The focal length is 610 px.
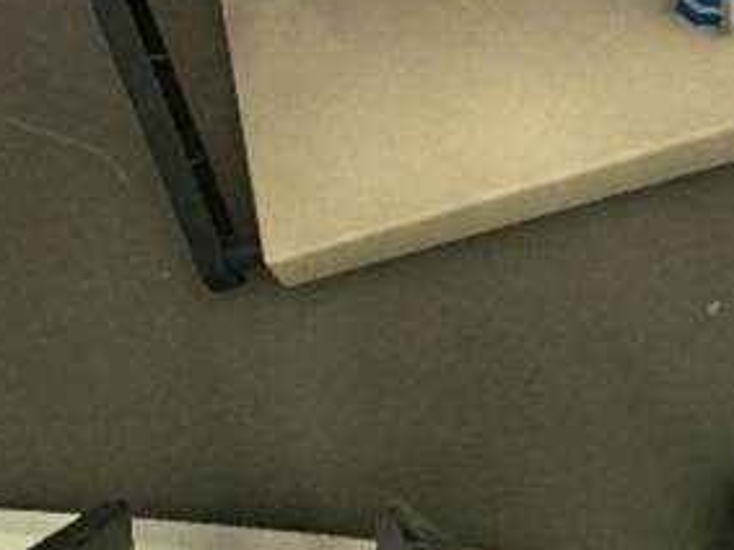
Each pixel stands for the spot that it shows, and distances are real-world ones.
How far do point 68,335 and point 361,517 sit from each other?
0.435 feet

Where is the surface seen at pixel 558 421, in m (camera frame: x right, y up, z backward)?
(0.052, -0.041, -0.190)

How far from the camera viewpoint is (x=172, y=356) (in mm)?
219

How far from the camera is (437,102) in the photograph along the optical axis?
0.683 ft

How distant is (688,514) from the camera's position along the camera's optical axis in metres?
0.177

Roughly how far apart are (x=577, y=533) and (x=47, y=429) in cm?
17.8

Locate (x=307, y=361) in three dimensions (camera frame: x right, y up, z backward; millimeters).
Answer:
(-23, -29, -209)

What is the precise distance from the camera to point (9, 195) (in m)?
0.265

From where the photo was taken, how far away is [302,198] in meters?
0.203

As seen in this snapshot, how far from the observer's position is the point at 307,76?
223 mm

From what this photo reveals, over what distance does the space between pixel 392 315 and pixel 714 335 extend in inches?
3.57

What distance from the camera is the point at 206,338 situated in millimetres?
219

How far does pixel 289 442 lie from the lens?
20.0 cm

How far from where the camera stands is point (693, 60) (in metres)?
0.197

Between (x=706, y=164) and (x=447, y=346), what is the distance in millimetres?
97

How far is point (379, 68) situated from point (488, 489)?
0.142 metres

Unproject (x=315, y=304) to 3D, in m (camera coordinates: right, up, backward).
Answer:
(-0.021, -0.010, -0.216)
